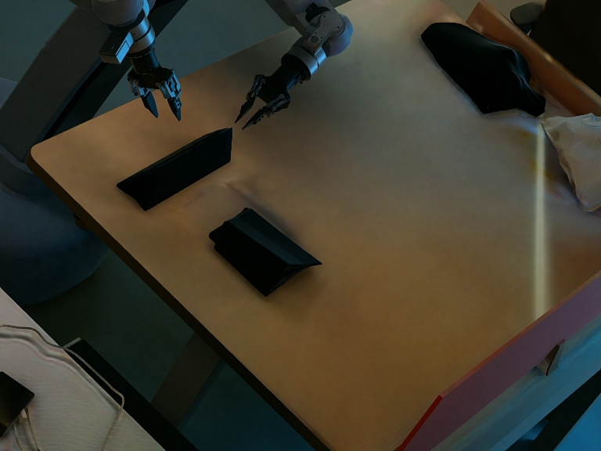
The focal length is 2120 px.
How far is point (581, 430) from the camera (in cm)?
554.5
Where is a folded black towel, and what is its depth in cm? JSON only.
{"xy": [221, 231], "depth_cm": 415.5}
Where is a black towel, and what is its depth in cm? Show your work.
Pixel: (191, 160)
Endpoints: (171, 152), (190, 184)
Apparent span = √((190 − 171)² + (184 − 152)²) = 37 px
Physical span ≈ 7.4 cm
Distance = focal length × physical span ÷ apparent span = 2120 × 7.4 ÷ 37 = 424.0 cm
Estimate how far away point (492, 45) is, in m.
5.140
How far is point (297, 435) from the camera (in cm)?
502.4
